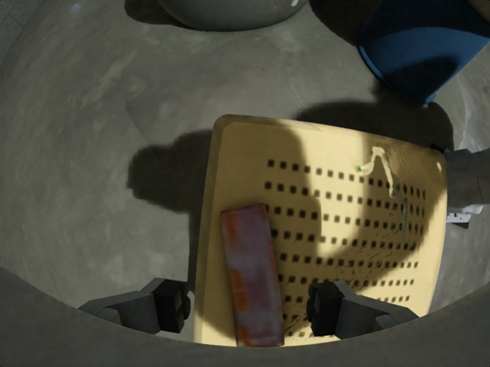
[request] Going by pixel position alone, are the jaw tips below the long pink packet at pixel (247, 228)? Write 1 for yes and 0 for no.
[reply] 1.
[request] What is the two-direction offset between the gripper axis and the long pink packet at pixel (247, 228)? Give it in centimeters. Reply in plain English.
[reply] Needs 0.4 centimeters to the left and 1.4 centimeters up to point at the long pink packet.
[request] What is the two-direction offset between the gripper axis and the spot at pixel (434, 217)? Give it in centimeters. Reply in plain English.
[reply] Needs 20.6 centimeters to the right and 1.2 centimeters up to point at the spot at pixel (434, 217).
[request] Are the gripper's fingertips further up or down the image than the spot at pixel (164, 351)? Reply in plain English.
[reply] The gripper's fingertips are further up in the image.
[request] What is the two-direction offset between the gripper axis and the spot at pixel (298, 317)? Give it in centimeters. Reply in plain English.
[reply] Needs 4.4 centimeters to the right and 7.4 centimeters down to point at the spot at pixel (298, 317).
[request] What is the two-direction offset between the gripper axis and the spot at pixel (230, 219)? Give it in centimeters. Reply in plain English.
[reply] Needs 1.8 centimeters to the left and 2.1 centimeters up to point at the spot at pixel (230, 219).
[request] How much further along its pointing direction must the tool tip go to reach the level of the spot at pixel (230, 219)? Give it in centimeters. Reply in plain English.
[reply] 8.7 centimeters from the fingertips.
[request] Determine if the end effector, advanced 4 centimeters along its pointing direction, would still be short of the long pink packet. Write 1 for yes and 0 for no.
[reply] 1
